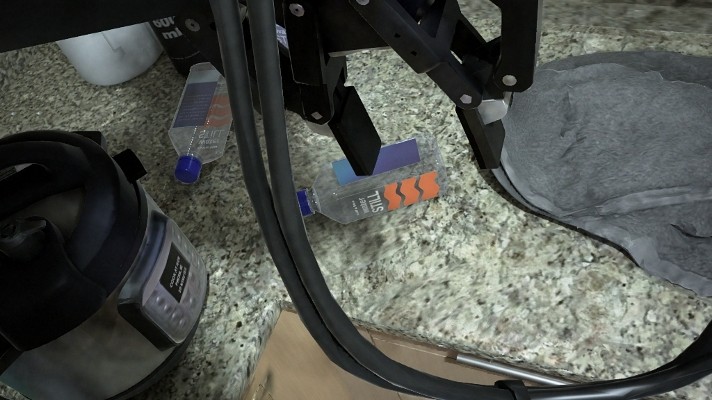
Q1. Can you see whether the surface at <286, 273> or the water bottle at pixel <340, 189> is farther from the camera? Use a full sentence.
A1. Between the surface at <286, 273> and the water bottle at pixel <340, 189>, the greater distance from the camera belongs to the water bottle at pixel <340, 189>.

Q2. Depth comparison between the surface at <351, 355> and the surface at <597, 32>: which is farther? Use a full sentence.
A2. Of the surface at <351, 355> and the surface at <597, 32>, the one with the larger depth is the surface at <597, 32>.

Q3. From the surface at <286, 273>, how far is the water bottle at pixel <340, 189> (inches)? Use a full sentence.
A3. The segment joining the surface at <286, 273> and the water bottle at pixel <340, 189> has a length of 26.2 in.

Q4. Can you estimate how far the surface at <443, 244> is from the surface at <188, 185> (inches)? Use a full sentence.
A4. The surface at <188, 185> and the surface at <443, 244> sit about 14.1 in from each other.

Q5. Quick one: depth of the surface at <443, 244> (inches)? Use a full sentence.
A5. The photo places the surface at <443, 244> at a depth of 31.4 in.

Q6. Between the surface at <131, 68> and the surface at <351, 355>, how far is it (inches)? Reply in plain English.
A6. Straight-line distance, the surface at <351, 355> to the surface at <131, 68>: 40.2 in.

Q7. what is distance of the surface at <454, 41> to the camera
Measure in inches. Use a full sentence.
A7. The camera sees the surface at <454, 41> at a depth of 10.7 in.

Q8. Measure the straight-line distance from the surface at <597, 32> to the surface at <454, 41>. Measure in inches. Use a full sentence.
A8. The distance of the surface at <597, 32> from the surface at <454, 41> is about 29.2 in.

